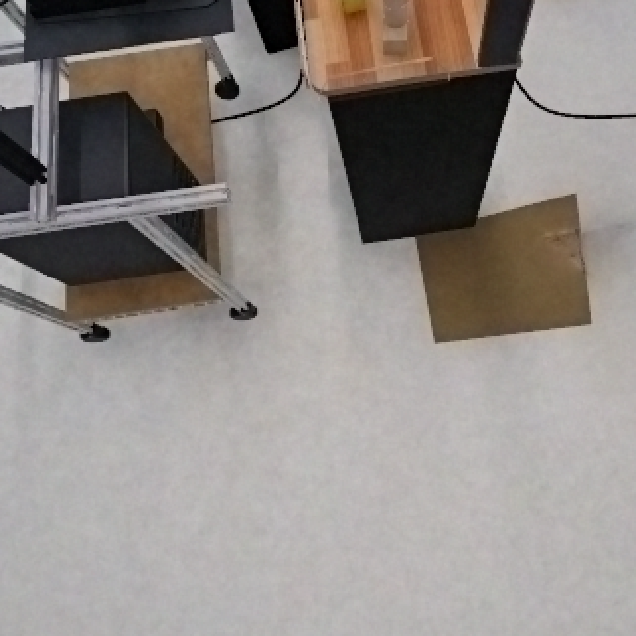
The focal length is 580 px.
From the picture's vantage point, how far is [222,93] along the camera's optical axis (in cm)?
130.5

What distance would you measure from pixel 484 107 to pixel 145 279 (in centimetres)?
65.7

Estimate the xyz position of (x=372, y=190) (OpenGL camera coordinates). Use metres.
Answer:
(0.095, 0.221, -0.963)

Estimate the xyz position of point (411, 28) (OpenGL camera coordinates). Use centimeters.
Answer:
(11.7, 36.3, -68.9)

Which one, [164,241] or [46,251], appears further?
[46,251]

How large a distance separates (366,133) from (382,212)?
27.7 cm

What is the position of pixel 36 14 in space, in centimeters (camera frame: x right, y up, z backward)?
(-32.8, 36.4, -71.1)

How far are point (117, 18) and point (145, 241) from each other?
32.2 centimetres

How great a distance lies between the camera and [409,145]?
82.8 cm

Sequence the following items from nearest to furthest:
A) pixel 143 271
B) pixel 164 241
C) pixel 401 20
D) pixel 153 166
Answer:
pixel 401 20, pixel 164 241, pixel 153 166, pixel 143 271

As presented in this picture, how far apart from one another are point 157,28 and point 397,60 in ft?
0.945

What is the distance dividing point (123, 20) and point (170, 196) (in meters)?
0.225

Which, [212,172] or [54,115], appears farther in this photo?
[212,172]

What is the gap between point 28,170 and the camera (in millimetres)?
657

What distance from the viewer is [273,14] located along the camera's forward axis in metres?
1.231

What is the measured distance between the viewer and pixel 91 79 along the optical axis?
119.1 centimetres

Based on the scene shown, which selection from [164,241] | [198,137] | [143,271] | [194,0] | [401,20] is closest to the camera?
[401,20]

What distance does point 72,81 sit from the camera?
119.7 centimetres

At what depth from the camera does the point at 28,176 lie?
677 mm

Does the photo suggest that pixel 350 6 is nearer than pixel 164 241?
Yes

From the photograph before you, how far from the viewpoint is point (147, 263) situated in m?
1.013

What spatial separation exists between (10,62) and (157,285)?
41.1cm

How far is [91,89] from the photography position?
1186 mm
